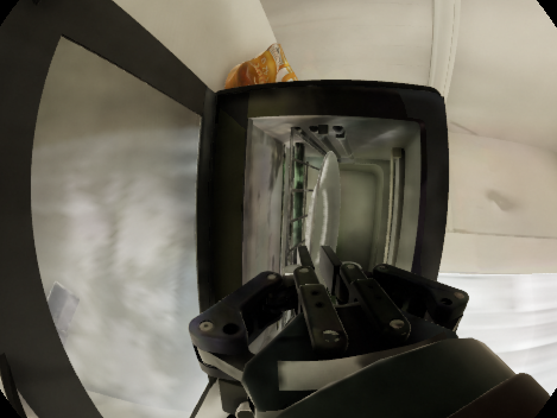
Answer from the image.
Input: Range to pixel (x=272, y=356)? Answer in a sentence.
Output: That's 2.5 in.
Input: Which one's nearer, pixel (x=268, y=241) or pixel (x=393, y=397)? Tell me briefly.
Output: Looks like pixel (x=393, y=397).
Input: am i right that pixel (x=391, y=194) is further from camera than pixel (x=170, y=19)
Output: yes
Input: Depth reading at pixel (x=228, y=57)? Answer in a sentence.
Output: Pixel (x=228, y=57) sits about 8.3 in away.
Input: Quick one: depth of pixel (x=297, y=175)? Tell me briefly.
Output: 10.3 in, roughly.
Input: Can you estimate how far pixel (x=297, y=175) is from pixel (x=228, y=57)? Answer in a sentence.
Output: I get 6.2 in.
